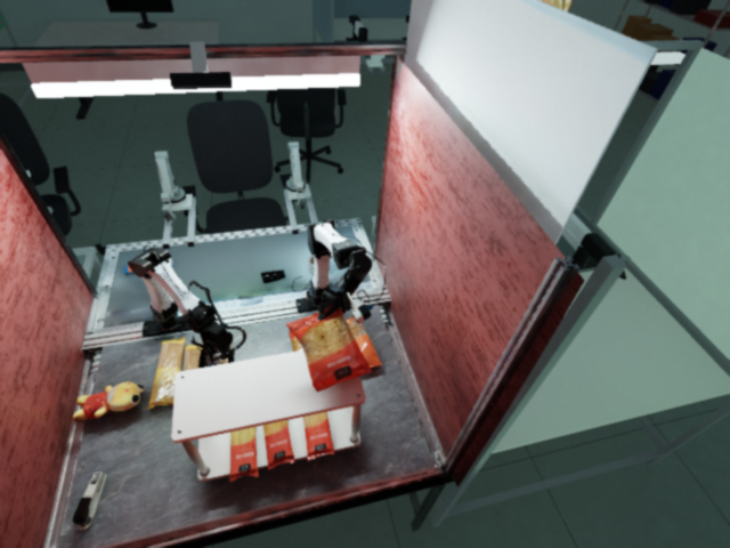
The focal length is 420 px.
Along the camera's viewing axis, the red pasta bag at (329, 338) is one hundred fifteen centimetres out.
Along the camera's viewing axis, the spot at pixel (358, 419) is one hundred twenty-three centimetres out.
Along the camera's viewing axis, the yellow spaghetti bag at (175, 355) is one hundred fifty-seven centimetres out.
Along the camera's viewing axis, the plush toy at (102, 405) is one hundred thirty-seven centimetres out.
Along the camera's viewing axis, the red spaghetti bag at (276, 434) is one hundred thirty-one centimetres out.
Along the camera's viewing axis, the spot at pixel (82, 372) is one hundred fifty-eight centimetres out.
